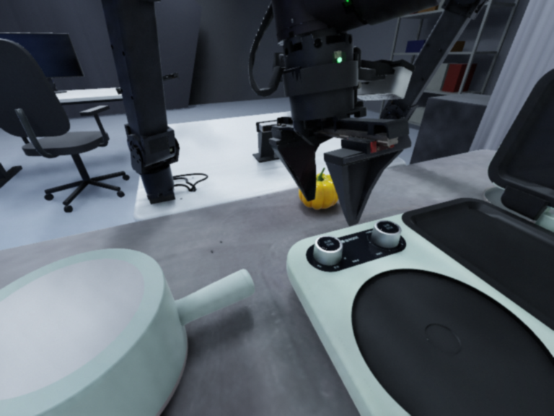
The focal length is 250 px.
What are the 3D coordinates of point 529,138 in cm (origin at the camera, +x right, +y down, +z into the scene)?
(36.2, -10.0, 35.3)

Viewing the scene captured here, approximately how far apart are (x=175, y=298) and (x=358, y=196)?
0.850 feet

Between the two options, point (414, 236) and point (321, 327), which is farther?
point (414, 236)

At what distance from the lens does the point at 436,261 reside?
0.290 meters

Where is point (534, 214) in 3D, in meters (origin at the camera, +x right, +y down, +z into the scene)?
(0.356, 0.008, 0.342)

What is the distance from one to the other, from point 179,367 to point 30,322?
0.124 m

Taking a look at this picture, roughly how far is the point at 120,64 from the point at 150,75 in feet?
0.127

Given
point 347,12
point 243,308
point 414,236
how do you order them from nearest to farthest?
point 347,12
point 243,308
point 414,236

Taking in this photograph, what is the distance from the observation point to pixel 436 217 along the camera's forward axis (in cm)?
37.9

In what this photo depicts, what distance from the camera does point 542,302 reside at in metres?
0.249

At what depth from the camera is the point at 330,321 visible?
8.93 inches

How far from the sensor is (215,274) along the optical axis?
353mm

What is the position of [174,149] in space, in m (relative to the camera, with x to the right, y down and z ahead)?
(-0.199, -0.113, 0.482)

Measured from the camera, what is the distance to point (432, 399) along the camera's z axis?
179mm

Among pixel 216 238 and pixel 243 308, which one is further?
pixel 216 238

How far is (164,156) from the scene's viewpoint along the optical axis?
0.471 meters

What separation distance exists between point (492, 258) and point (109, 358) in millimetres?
404

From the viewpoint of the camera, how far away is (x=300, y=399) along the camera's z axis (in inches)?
8.77

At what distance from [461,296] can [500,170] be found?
0.825 ft

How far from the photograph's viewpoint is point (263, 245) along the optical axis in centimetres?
40.4

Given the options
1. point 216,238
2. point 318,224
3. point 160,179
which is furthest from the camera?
point 160,179

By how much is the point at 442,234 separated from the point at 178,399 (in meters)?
0.369

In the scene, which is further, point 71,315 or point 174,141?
point 174,141
